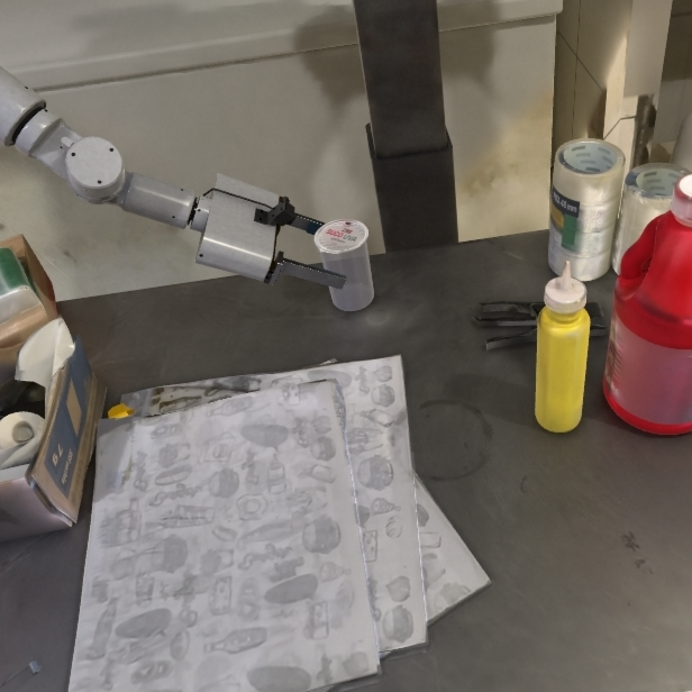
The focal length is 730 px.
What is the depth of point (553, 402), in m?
0.826
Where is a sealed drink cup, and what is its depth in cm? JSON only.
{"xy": [347, 254], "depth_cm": 97.9}
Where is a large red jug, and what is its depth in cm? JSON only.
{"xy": [679, 362], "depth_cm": 75.7}
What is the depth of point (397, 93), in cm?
116.5
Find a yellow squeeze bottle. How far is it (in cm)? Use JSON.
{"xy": [557, 349], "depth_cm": 76.7}
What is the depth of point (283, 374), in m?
0.962
